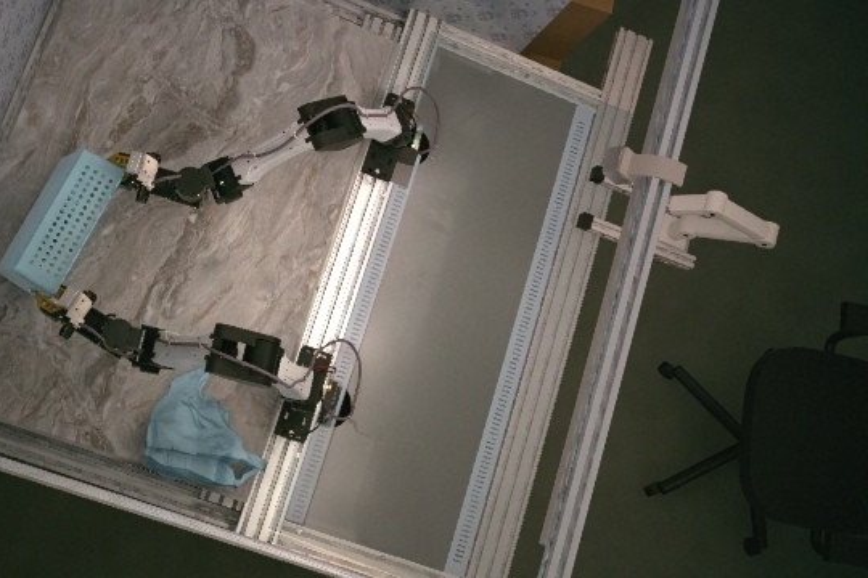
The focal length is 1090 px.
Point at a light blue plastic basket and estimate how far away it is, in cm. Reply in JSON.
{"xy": [61, 190], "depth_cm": 204.8}
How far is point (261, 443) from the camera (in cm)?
227.1
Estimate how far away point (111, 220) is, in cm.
227.8
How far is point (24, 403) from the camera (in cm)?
217.8
